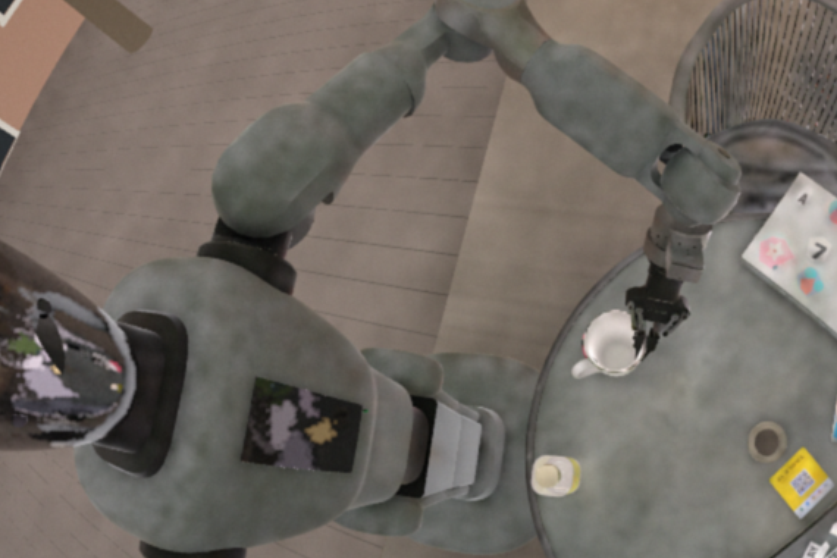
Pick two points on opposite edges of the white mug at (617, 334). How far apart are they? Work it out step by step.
Real size ~ 9.6 cm
Edges: (604, 372), (625, 312)
Apparent size = sqrt((625 - 604)**2 + (372 - 312)**2) = 64 px
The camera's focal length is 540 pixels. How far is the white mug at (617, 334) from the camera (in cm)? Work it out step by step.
Distance from the camera = focal length * real size / apparent size = 540 * 9.6 / 64 = 81.0 cm
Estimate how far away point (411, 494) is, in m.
0.762
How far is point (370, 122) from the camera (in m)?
0.540
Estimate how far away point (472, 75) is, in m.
2.167
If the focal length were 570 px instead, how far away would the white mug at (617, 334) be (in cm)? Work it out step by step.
Distance from the camera = focal length * real size / apparent size = 570 * 9.6 / 64 = 85.5 cm
